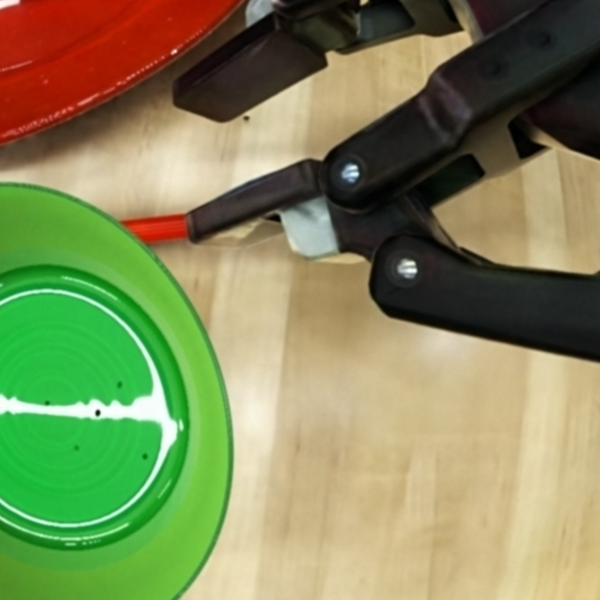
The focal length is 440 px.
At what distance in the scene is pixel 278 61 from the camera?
94 millimetres

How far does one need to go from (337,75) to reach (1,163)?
0.482 ft

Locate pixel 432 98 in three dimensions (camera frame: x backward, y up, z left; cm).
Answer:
(-6.0, 3.0, -2.1)

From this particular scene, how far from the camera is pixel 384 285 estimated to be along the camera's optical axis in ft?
0.224

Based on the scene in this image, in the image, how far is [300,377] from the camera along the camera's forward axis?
0.152 m

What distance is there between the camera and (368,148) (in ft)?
0.226

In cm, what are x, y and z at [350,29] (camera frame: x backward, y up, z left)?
(-8.9, 6.3, -1.2)

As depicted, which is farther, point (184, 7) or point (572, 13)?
point (184, 7)

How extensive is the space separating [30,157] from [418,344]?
0.168m

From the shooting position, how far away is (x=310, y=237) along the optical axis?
3.26 inches

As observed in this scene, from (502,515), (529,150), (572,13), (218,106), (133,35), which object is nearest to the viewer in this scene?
(572,13)

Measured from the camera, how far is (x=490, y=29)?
0.058 metres

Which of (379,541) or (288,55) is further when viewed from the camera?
(379,541)

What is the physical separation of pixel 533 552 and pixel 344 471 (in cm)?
10.7

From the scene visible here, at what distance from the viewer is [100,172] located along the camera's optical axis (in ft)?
0.484

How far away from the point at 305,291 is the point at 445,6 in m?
0.104

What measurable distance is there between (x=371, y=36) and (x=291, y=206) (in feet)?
0.159

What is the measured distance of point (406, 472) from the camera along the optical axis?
0.155 m

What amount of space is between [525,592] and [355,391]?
0.451 ft

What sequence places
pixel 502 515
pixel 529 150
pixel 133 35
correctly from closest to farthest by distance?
1. pixel 529 150
2. pixel 133 35
3. pixel 502 515

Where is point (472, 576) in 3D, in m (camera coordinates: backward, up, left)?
(-0.154, -0.120, -0.074)

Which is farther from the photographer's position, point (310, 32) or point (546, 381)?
point (546, 381)

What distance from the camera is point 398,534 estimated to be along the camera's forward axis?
0.151 meters
